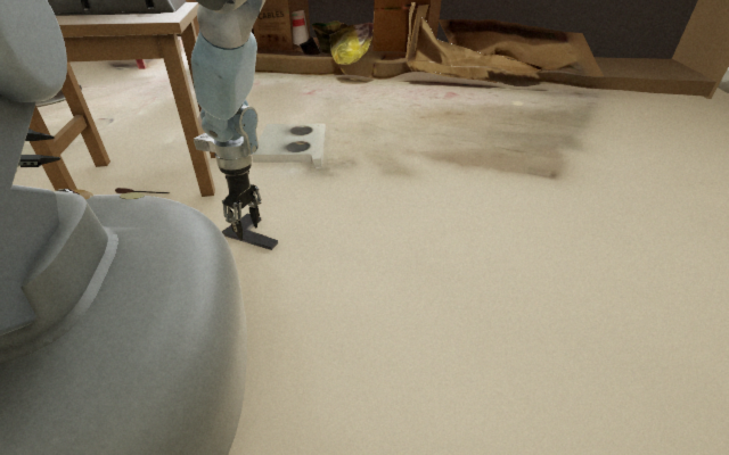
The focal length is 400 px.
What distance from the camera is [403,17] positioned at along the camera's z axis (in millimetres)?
1986

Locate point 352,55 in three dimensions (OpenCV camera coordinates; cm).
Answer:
(-5.9, -85.1, 195.0)

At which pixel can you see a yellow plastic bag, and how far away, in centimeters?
(349, 52), 196.0 centimeters

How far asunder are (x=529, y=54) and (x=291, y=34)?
1227 mm

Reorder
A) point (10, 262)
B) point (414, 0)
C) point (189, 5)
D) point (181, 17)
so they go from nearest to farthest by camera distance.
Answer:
point (10, 262)
point (181, 17)
point (189, 5)
point (414, 0)

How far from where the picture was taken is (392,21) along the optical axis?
1.999 metres

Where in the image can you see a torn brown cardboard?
[531,44]

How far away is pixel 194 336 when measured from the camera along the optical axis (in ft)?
1.526

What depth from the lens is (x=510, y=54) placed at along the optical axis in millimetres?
1938

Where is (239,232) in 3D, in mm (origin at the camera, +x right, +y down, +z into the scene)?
(-296, 12, 937)

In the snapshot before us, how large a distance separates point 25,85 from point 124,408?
0.342 metres

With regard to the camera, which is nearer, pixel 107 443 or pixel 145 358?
pixel 107 443

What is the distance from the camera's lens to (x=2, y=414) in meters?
0.369

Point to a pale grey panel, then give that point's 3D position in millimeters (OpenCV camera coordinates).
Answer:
(306,146), at (-199, -282, 1369)

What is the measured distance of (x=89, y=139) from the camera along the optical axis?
123.3 centimetres

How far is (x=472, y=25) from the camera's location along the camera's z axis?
2.059 meters

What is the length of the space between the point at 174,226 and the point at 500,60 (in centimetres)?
184.6

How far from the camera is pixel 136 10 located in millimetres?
944

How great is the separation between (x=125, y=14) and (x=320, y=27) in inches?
53.86

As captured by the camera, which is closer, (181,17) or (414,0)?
(181,17)
